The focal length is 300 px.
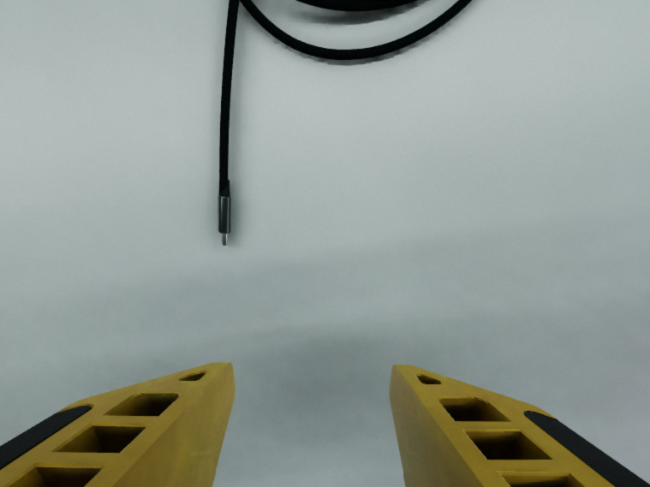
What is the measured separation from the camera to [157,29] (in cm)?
14.9

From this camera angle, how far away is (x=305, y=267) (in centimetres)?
17.1

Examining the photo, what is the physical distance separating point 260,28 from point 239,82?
1.04 inches

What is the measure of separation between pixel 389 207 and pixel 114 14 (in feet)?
0.534

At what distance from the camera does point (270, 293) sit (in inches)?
6.81

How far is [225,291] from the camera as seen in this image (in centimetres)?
17.2

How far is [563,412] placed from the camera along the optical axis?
0.633 feet

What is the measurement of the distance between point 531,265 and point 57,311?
279 mm

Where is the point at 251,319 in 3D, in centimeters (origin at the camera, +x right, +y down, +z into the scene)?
(-4.4, 4.7, 17.5)

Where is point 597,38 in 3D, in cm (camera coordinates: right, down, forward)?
(13.7, -10.2, 15.6)

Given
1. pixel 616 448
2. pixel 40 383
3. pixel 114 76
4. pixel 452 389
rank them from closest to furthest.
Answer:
pixel 452 389, pixel 114 76, pixel 40 383, pixel 616 448

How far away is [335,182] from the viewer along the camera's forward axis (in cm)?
16.4

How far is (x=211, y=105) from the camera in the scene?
0.155 meters

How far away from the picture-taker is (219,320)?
0.573ft

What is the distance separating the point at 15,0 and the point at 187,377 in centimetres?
19.5

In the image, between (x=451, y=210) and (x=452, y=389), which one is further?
(x=451, y=210)

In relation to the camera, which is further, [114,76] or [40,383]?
[40,383]
